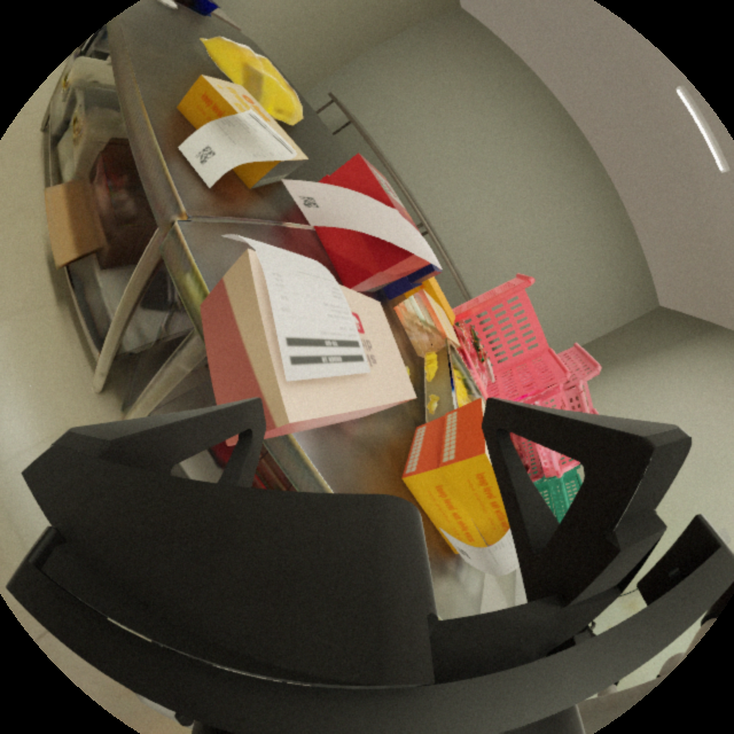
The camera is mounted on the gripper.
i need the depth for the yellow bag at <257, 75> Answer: 365 mm
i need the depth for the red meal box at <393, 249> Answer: 367 mm
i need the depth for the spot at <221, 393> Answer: 172 mm
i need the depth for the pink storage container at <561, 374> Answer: 741 mm
